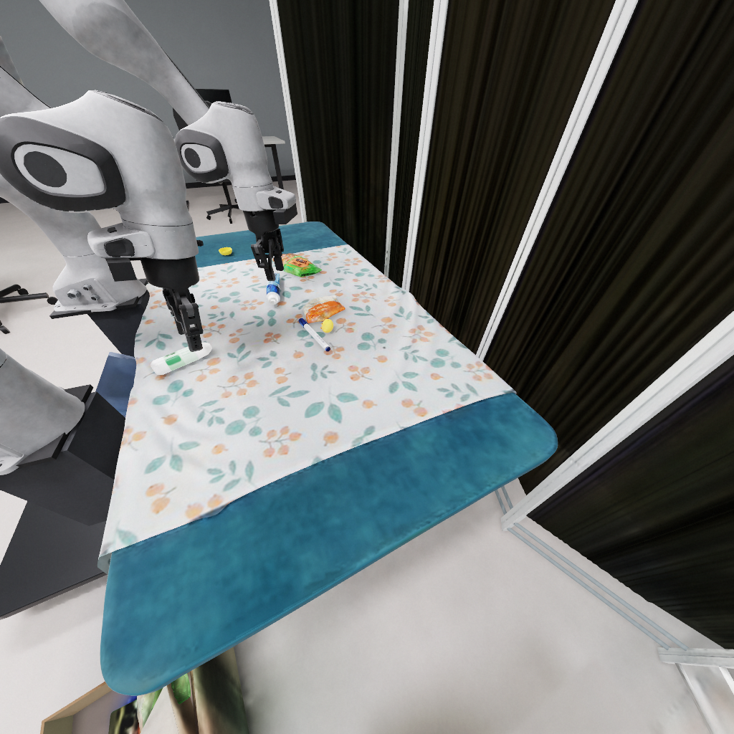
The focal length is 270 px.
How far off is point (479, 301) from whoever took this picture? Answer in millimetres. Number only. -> 1022
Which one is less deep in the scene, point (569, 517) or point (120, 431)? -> point (120, 431)
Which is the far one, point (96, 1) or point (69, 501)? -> point (69, 501)
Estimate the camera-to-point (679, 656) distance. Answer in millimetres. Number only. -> 709
